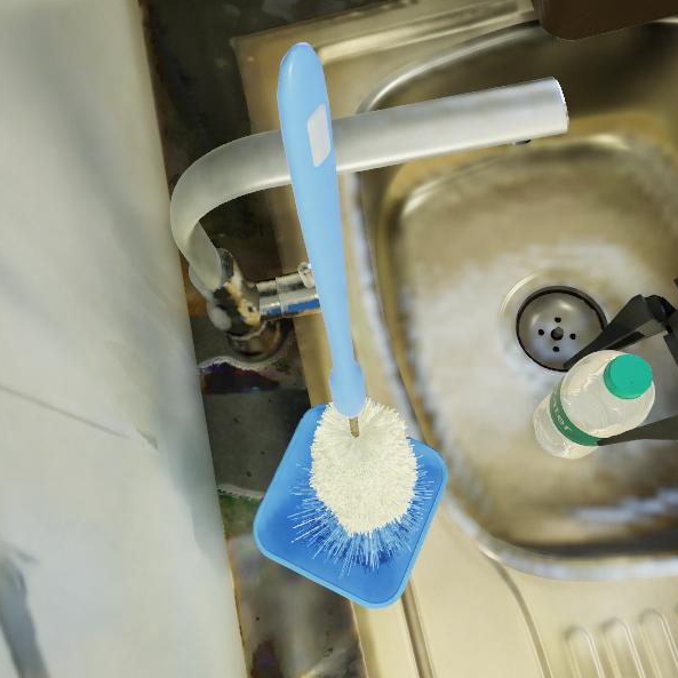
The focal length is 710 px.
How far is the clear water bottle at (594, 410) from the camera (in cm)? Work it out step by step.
Real size ≈ 5.3 cm
Edge pixels: (563, 377), (616, 434)
Size in pixels = sqrt((616 - 563)^2 + (434 - 377)^2) = 78 px
Depth = focal length * real size / size in pixels = 710 * 5.3 / 78 = 48.2 cm
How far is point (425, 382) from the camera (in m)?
0.667
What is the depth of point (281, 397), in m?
0.493
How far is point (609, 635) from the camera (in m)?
0.435
